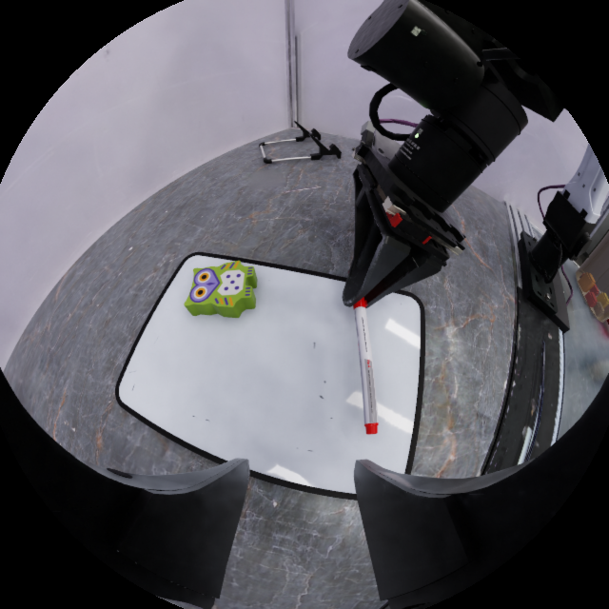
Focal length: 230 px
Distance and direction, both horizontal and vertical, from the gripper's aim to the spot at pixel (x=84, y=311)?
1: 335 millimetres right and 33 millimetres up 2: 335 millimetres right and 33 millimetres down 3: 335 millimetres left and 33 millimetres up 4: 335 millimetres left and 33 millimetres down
3: 335 millimetres left and 33 millimetres up
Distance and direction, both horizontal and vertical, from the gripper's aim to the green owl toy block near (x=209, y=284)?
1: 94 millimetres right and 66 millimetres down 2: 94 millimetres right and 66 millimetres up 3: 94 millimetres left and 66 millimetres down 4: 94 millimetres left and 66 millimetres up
4: 94 millimetres left and 66 millimetres up
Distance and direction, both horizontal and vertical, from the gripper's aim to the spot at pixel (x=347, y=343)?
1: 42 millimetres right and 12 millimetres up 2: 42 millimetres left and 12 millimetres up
1: 42 millimetres right and 12 millimetres up
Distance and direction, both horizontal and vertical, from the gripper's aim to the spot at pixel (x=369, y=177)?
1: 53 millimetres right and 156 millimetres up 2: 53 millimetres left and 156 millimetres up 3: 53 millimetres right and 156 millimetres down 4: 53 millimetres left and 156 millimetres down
1: 53 millimetres right and 156 millimetres up
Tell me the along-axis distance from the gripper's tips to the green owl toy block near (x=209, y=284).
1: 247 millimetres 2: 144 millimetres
2: 144 millimetres
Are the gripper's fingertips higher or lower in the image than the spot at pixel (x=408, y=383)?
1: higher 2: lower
2: lower
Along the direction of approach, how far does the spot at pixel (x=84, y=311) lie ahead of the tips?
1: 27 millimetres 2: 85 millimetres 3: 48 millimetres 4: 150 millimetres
4: 150 millimetres
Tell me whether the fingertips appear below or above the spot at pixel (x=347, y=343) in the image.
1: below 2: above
1: below
